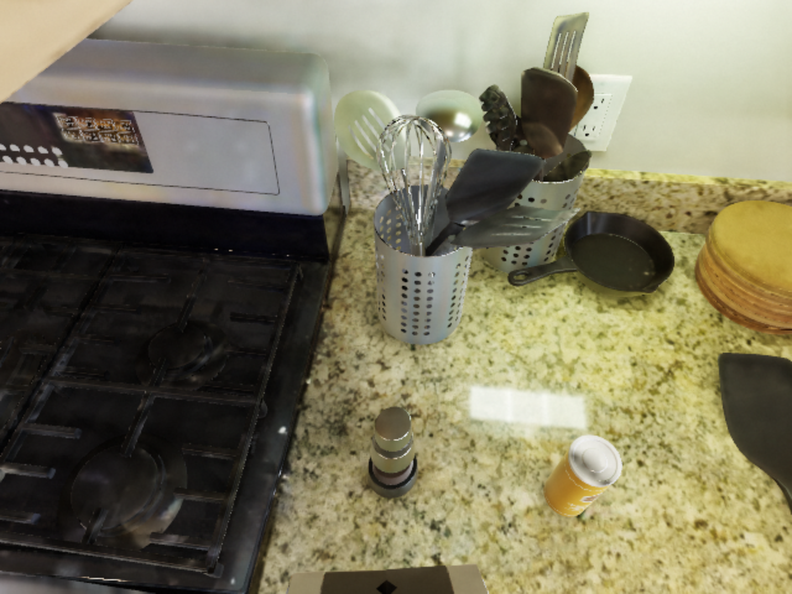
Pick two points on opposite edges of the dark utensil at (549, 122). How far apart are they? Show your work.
Actual span ≈ 9.9 cm
Edge pixels: (549, 70), (549, 157)
Span in the image = 157 - 70 = 87 px
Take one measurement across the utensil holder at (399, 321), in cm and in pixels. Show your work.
Actual span ≈ 11.3 cm
Edge pixels: (376, 270), (470, 265)
Span in the image = √((470 - 376)² + (270 - 265)²) = 94 px
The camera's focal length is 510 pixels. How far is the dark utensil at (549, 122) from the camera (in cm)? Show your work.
Depth = focal length · actual span / span in the image = 510 · 9.9 / 87 = 58.0 cm
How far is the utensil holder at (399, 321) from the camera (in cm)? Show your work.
Depth = focal length · actual span / span in the image = 510 · 11.3 / 94 = 61.3 cm
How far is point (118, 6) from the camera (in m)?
0.189
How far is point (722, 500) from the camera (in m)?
0.569
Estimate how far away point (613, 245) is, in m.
0.800
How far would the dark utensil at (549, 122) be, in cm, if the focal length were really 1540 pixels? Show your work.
Depth = focal length · actual span / span in the image = 1540 · 9.9 / 87 = 175.2 cm
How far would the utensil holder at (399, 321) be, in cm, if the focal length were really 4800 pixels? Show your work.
Depth = focal length · actual span / span in the image = 4800 · 11.3 / 94 = 577.0 cm
